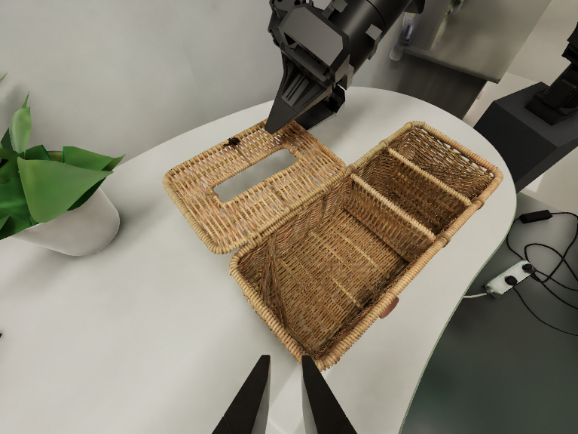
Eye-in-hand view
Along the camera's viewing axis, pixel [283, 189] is 0.288 meters out.
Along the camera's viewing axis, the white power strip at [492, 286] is 1.043 meters out.
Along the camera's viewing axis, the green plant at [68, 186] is 0.231 meters out.
